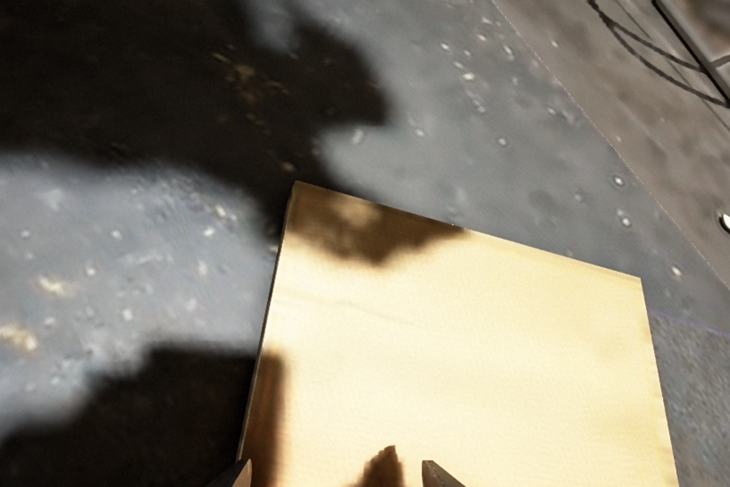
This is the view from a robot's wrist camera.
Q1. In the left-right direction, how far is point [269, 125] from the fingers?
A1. left 3 cm

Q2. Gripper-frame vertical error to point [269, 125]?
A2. up 11 cm

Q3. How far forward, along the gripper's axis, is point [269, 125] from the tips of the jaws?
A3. approx. 9 cm

